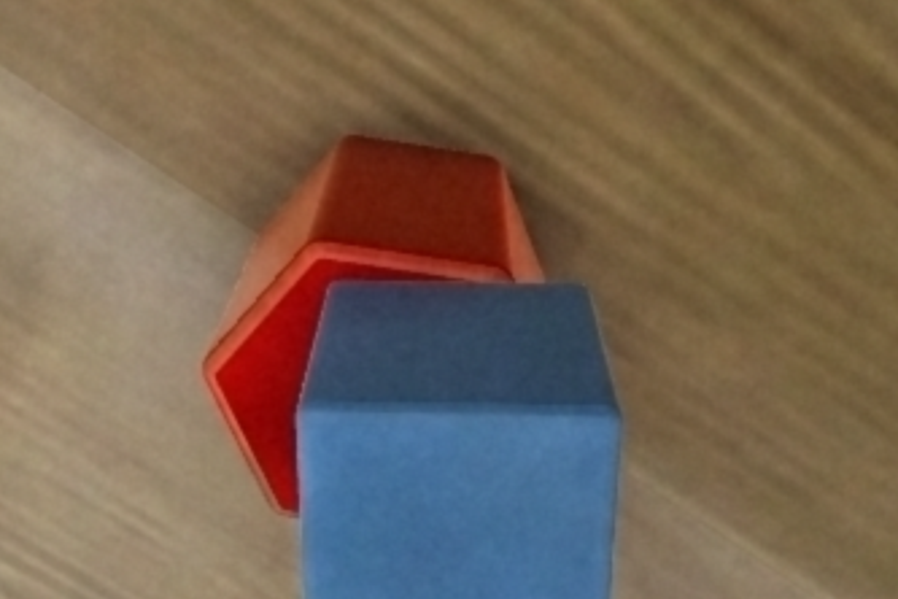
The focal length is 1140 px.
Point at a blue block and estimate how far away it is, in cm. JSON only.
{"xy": [449, 530], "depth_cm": 10.5}
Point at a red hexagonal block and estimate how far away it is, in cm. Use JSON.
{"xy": [360, 209], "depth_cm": 13.7}
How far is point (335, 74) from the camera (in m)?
0.160
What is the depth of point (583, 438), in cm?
10.1
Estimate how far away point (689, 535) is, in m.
0.186
